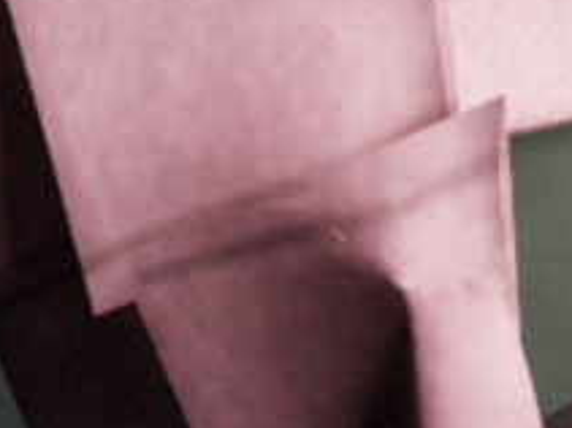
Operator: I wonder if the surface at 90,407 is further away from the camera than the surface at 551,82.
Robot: Nope
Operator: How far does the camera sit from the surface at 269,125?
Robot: Approx. 6.7 in
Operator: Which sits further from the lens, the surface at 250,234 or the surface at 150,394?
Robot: The surface at 150,394
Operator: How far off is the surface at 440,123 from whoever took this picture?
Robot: Approx. 6.1 in
